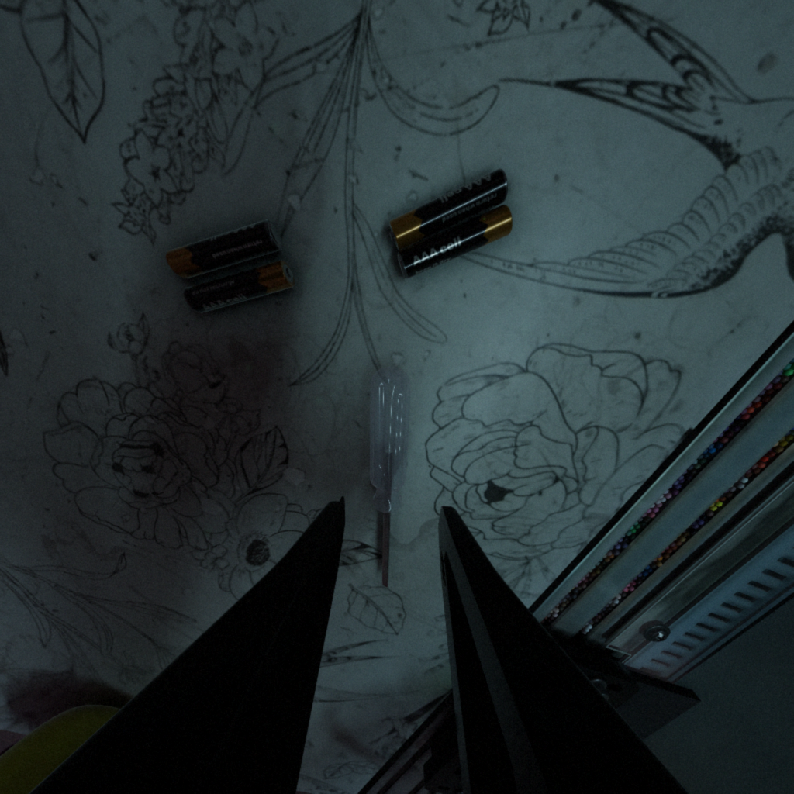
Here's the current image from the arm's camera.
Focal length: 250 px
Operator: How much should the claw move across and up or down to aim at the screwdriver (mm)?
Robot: Left: 3 millimeters, up: 13 millimeters.
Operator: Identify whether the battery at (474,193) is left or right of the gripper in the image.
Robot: Right.
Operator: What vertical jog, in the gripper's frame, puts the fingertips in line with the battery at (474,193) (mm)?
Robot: Up: 109 millimeters.
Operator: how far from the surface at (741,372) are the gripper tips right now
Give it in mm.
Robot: 177 millimeters.
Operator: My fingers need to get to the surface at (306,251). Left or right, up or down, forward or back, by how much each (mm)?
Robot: Left: 37 millimeters, up: 92 millimeters, forward: 54 millimeters.
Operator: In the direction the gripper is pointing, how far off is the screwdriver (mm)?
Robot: 24 millimeters.
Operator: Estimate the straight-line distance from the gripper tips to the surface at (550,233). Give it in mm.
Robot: 130 millimeters.
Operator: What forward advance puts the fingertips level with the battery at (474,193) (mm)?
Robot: 47 millimeters.
